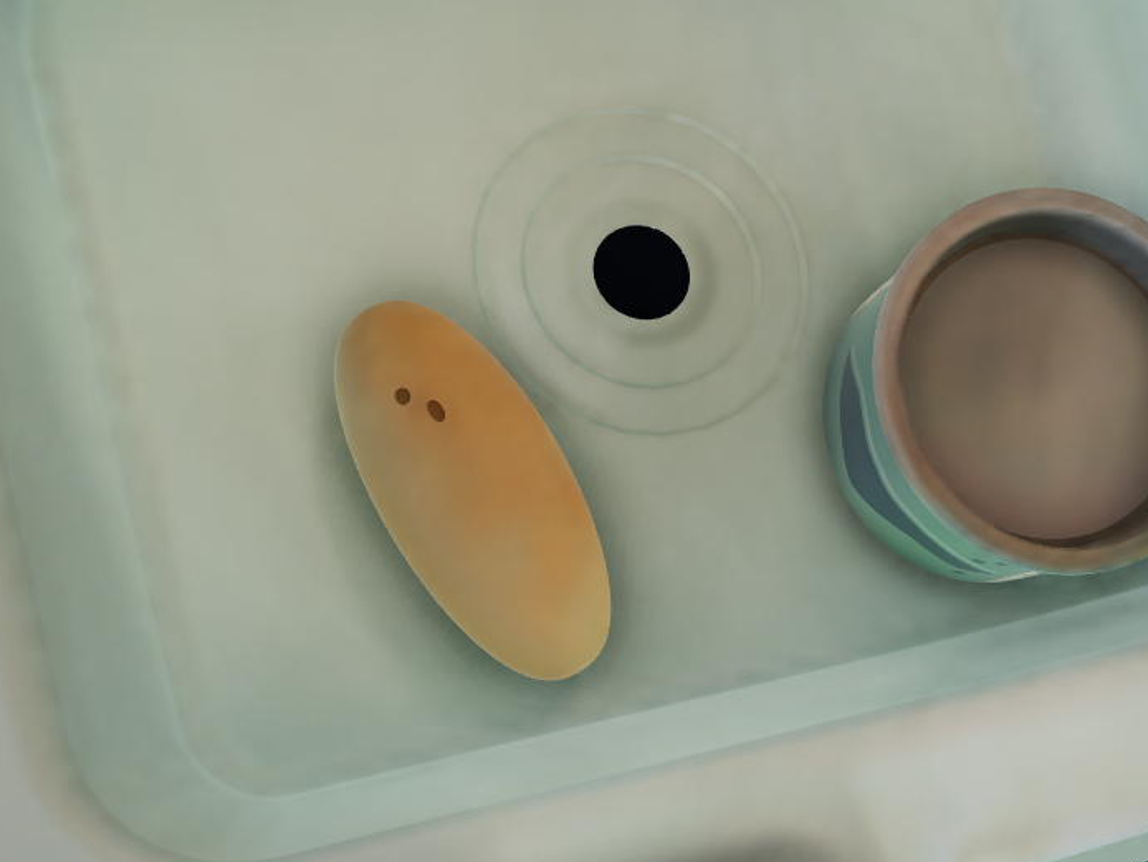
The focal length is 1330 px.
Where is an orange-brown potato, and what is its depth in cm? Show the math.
Location: (439, 477)
Edges: (369, 306), (578, 671)
Apparent size = √((578 − 369)² + (671 − 306)²) = 421 px
Physical size ≈ 6.6 cm
Distance = focal length × physical size / apparent size = 1330 × 6.6 / 421 = 20.9 cm
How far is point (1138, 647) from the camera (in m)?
0.191
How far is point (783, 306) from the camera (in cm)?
24.8
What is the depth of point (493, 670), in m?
0.229
